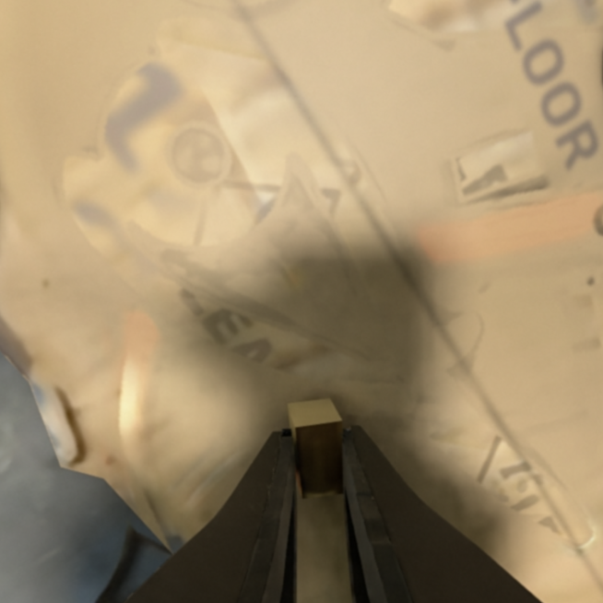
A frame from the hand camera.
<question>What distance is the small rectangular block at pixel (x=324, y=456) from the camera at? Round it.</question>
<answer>The small rectangular block at pixel (x=324, y=456) sits 9 cm from the camera.</answer>
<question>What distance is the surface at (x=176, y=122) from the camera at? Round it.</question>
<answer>The surface at (x=176, y=122) sits 9 cm from the camera.</answer>
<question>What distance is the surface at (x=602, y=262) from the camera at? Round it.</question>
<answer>The surface at (x=602, y=262) sits 10 cm from the camera.</answer>
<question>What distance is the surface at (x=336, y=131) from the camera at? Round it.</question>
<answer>The surface at (x=336, y=131) sits 9 cm from the camera.</answer>
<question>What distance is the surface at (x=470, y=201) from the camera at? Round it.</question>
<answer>The surface at (x=470, y=201) sits 9 cm from the camera.</answer>
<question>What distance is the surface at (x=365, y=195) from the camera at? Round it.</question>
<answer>The surface at (x=365, y=195) sits 9 cm from the camera.</answer>
